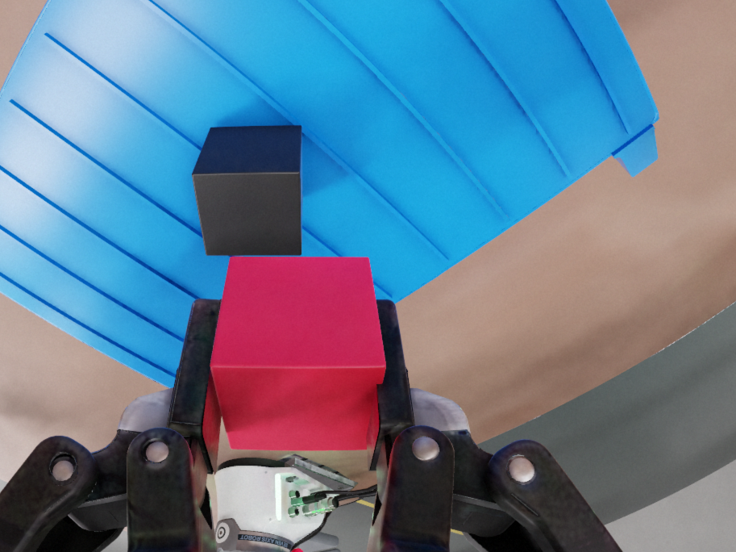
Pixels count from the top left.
Between the red cube at pixel (295,372) and the black cube at pixel (236,200), the one more in the foreground is the red cube.
The real-world width of the red cube at pixel (295,372) is close to three centimetres.
Taking depth into account, the red cube at pixel (295,372) and the black cube at pixel (236,200) are eight centimetres apart.
The breadth of the black cube at pixel (236,200) is about four centimetres.
